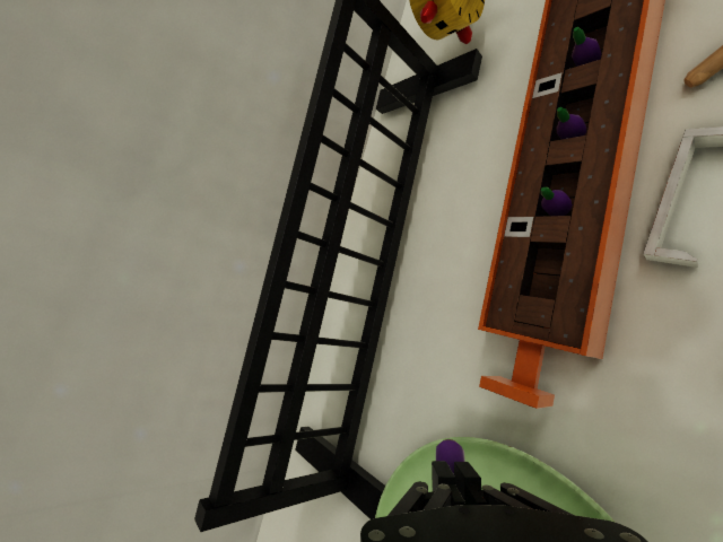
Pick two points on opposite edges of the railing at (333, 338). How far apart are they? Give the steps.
Physical span ~ 42.9 cm
Edges: (288, 506), (415, 40)
Span in pixels = sqrt((415 - 288)**2 + (506 - 40)**2) = 483 px
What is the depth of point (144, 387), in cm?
31.3
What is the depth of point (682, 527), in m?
0.172
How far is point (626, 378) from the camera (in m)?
0.201
